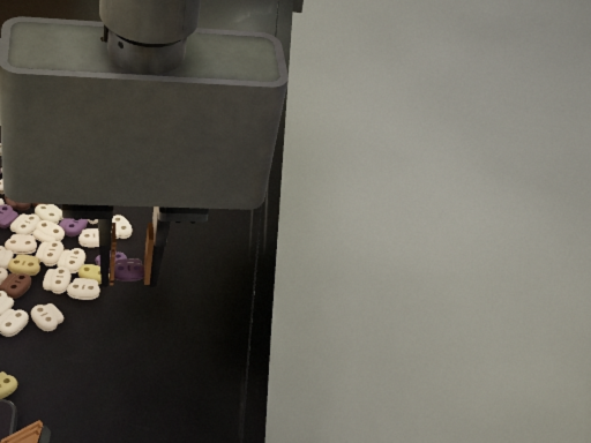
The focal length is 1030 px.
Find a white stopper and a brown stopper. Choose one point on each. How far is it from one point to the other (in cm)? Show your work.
White stopper: at (43, 230), depth: about 67.3 cm
Brown stopper: at (15, 284), depth: about 63.3 cm
Offset across the image: about 3.4 cm
Depth offset = 67.3 - 63.3 = 4.0 cm
Distance = sqrt(offset across the image^2 + depth offset^2) = sqrt(3.4^2 + 4.0^2) = 5.2 cm
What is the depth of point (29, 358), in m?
0.599
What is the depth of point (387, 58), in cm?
233.6
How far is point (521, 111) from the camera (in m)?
2.239
